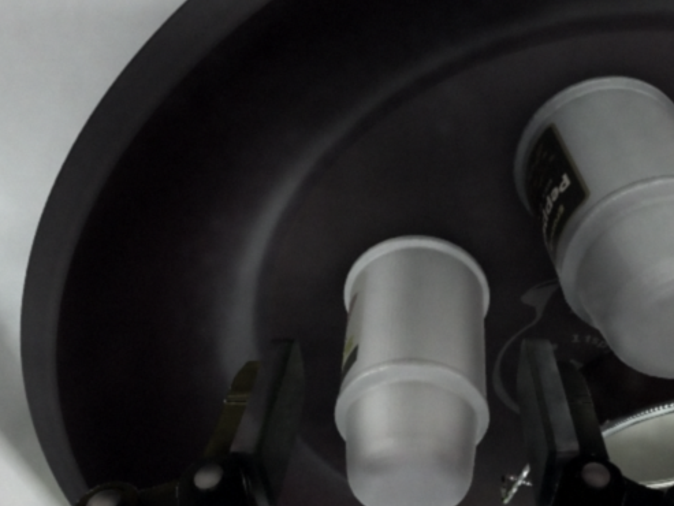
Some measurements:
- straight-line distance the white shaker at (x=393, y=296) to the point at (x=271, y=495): 2 inches.
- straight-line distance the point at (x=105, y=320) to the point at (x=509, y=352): 5 inches.
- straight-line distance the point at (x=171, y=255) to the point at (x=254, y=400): 2 inches.
